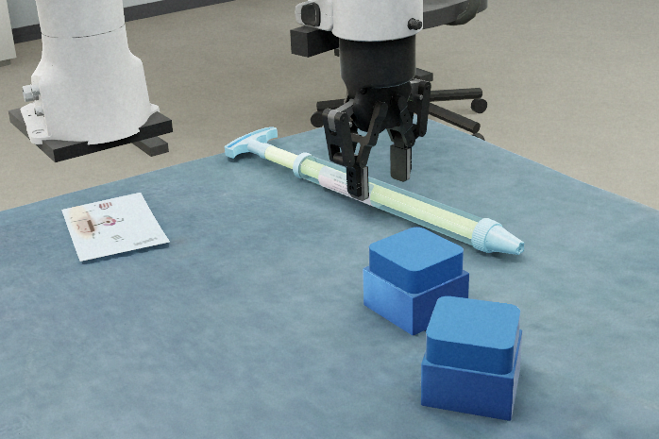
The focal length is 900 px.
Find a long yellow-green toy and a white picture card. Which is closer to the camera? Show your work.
Long yellow-green toy: pixel (470, 228), depth ≈ 85.5 cm
White picture card: pixel (110, 236), depth ≈ 94.7 cm
Compare the depths: 85.5 < 94.7
Closer: long yellow-green toy
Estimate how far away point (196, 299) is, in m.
0.82
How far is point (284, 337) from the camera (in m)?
0.75
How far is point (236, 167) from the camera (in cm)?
110.0
